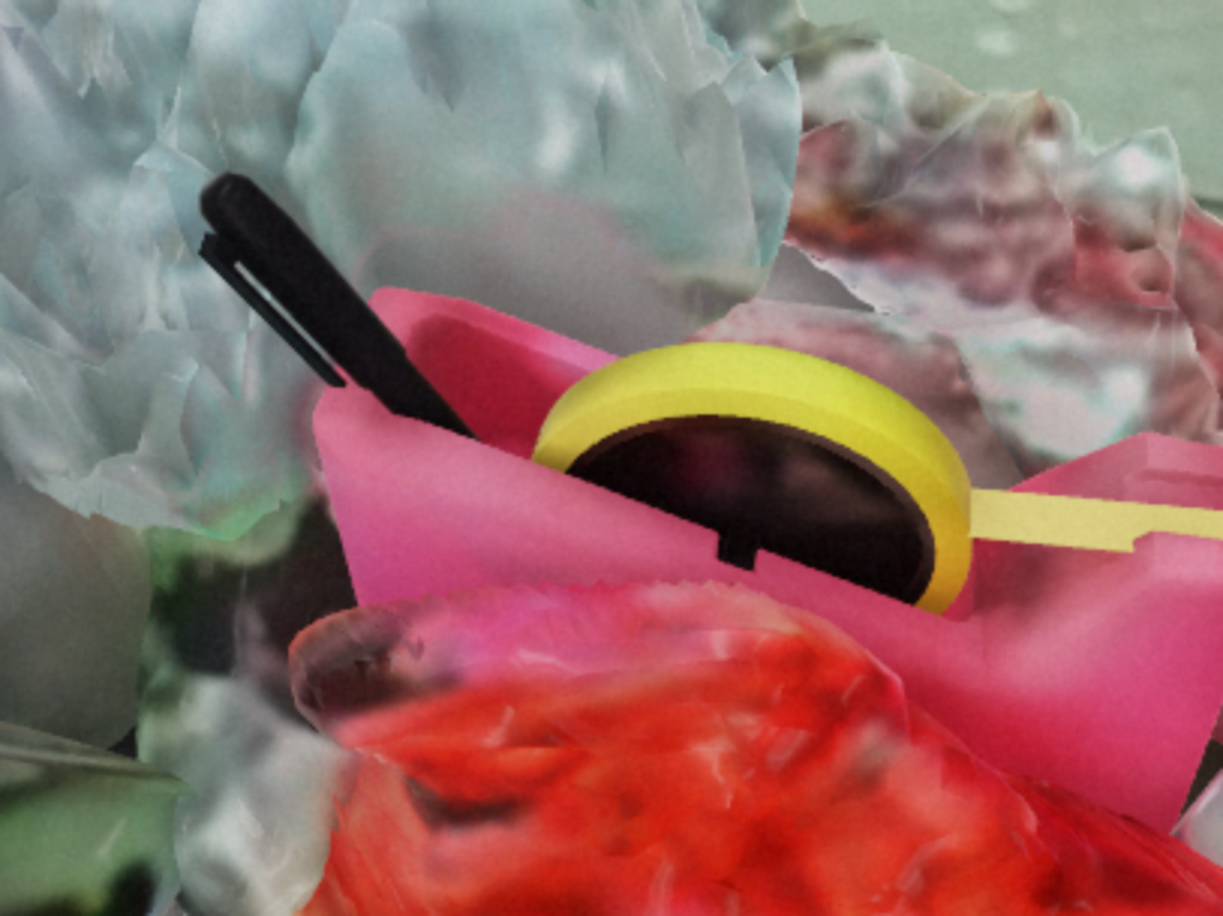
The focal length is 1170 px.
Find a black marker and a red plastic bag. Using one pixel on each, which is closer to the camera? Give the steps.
Black marker: at (223, 202), depth ≈ 18.1 cm
Red plastic bag: at (665, 866), depth ≈ 20.6 cm
Compare the depths: 18.1 < 20.6
Answer: black marker
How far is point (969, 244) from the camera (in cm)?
34.0
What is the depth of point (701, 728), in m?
0.21
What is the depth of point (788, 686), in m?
0.20
